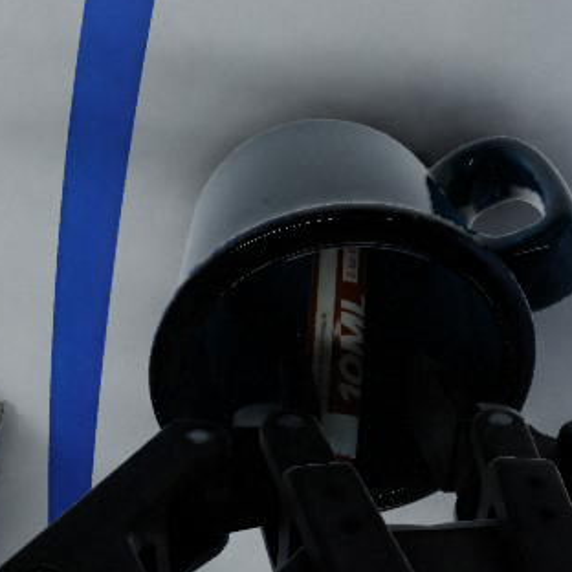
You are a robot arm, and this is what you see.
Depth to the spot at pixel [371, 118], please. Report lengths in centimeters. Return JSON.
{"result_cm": 22.0}
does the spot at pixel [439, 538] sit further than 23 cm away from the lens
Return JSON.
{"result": false}
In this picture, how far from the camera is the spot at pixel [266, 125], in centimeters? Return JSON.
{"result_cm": 22.0}
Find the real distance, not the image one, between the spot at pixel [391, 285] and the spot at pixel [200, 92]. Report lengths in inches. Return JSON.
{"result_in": 4.0}
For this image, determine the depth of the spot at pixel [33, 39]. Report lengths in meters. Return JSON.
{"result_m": 0.199}
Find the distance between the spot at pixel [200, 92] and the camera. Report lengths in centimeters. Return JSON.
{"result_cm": 21.3}
